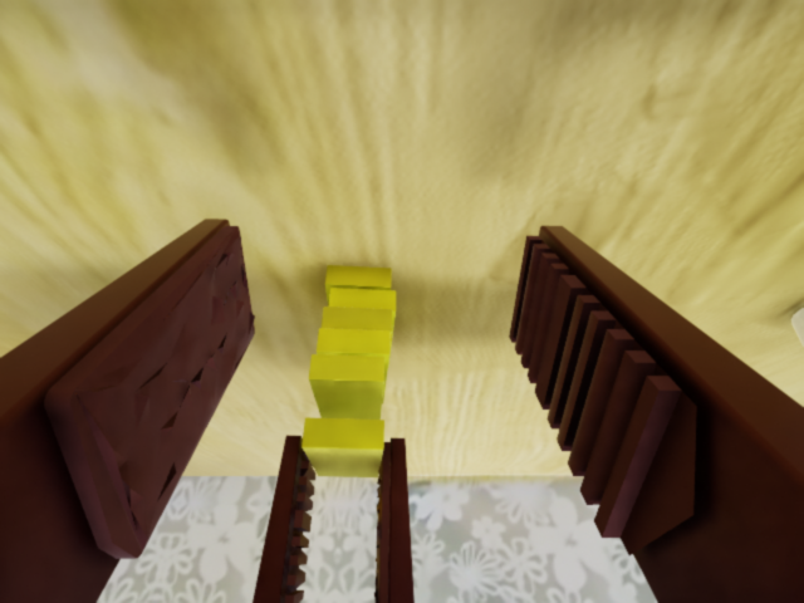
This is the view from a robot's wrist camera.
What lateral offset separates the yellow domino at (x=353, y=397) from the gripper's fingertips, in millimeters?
Left 11 mm
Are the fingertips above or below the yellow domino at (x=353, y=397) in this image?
Above
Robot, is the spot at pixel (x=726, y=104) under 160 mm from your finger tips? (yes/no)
Yes
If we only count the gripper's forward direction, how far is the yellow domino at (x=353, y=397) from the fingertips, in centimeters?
Approximately 3.0 cm
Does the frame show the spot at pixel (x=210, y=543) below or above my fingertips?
Below
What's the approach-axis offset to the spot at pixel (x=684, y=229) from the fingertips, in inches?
Approximately 1.7 in
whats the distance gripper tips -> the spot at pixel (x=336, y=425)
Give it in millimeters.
Approximately 48 mm
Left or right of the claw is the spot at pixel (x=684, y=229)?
Right
